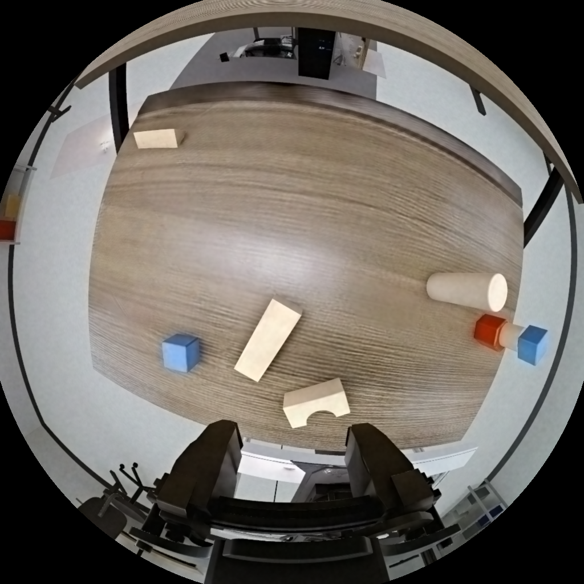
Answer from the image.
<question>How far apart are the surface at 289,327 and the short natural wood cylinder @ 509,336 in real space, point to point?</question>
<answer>Around 9.7 in.</answer>
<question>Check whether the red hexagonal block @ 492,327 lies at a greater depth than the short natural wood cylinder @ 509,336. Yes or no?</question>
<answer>Yes</answer>
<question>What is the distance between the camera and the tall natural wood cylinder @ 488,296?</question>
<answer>The depth is 4.1 in.</answer>
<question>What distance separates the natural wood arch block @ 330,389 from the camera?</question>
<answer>7.3 in or so.</answer>
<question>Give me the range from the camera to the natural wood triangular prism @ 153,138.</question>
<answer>Close to 6.7 in.</answer>
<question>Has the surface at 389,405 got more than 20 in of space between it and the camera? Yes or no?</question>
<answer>No</answer>
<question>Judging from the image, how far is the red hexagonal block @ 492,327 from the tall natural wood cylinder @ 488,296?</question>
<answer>Approximately 4.6 in.</answer>
